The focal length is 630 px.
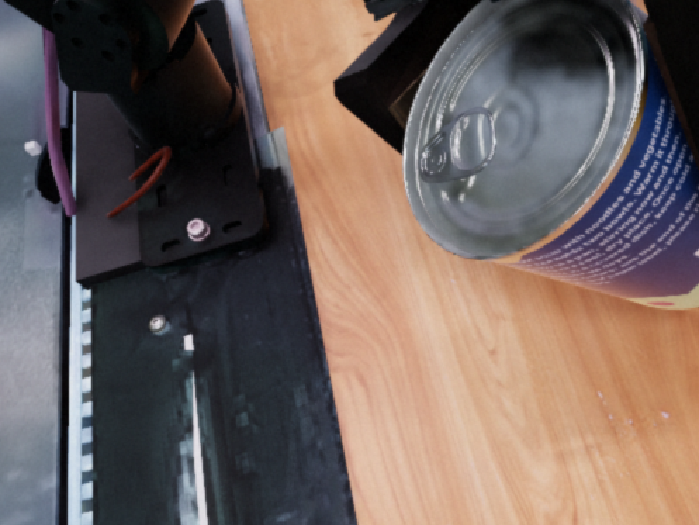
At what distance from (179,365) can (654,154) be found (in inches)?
9.57

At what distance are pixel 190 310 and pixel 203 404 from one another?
0.053 metres

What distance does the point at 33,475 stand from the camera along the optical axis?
1.010 ft

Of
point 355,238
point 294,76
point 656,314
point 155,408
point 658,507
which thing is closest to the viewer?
point 658,507

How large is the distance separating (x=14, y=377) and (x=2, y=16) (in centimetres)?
31.5

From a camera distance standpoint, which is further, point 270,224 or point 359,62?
point 270,224

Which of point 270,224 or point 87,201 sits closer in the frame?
point 270,224

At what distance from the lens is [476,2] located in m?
0.243

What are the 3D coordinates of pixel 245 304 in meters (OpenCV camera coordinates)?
(-0.054, 0.022, 0.328)

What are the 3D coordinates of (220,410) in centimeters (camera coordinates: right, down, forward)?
(-6.2, 7.1, 30.3)

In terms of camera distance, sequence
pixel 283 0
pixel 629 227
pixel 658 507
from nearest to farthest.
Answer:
pixel 629 227 → pixel 658 507 → pixel 283 0

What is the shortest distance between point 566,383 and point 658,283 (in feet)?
0.298

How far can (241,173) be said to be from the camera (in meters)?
0.352

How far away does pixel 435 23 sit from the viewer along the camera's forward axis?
0.231m

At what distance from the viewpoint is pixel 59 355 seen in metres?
0.338

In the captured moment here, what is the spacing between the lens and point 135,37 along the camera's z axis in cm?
27.3

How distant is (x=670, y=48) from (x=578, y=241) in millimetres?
52

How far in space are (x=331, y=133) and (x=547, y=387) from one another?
19.0cm

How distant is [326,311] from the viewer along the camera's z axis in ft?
1.047

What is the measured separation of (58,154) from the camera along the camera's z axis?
13.70 inches

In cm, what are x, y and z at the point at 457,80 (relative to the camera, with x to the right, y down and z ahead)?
(3.6, -6.1, 20.9)

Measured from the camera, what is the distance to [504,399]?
282 mm
